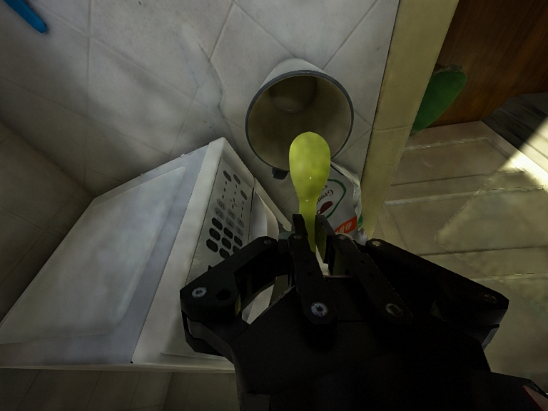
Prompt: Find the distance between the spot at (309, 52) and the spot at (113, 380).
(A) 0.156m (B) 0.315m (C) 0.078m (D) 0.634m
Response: D

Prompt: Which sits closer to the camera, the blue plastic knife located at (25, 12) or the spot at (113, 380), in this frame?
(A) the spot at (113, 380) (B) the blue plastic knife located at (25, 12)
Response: B

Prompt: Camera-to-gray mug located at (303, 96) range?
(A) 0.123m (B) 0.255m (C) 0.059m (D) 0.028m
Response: B

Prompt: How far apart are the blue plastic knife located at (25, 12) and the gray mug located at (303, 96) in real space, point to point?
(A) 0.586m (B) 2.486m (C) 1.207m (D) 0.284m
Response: D

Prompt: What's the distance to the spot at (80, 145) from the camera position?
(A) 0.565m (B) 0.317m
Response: B

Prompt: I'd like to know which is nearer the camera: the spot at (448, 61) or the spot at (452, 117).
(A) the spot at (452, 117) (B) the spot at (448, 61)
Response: B

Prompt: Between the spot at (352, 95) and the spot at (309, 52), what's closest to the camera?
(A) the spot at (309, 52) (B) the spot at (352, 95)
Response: A

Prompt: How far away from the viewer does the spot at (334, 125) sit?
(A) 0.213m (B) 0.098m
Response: A

